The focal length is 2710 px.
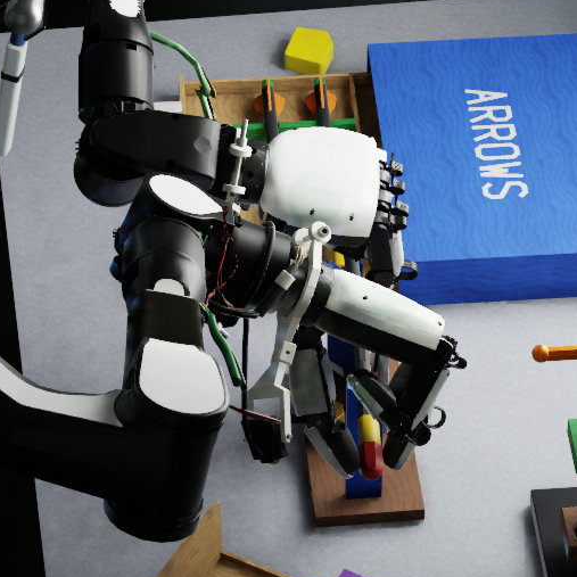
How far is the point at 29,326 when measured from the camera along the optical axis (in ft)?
7.536

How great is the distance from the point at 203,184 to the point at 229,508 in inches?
11.05

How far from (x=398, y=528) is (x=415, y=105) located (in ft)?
1.539

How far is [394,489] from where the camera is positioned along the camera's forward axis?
2133mm

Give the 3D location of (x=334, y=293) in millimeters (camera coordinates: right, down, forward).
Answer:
(32, 3, 1915)

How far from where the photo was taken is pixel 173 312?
1.761 m

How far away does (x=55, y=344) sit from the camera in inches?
89.76

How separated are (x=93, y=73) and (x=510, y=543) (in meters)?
0.486

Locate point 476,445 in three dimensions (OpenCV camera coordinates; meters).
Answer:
(0.151, 0.127, 2.186)

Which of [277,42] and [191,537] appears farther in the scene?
[277,42]

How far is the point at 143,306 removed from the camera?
1762 millimetres

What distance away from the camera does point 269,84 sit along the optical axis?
8.097 feet

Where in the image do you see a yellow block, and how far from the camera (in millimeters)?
(303, 56), 2539 millimeters

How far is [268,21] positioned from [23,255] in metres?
0.399

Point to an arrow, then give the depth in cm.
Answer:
(320, 97), 247.1 cm

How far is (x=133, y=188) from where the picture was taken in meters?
2.031

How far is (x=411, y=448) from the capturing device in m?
1.991

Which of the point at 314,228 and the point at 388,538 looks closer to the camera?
the point at 314,228

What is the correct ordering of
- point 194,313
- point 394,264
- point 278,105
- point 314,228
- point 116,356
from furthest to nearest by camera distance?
point 278,105, point 116,356, point 394,264, point 314,228, point 194,313
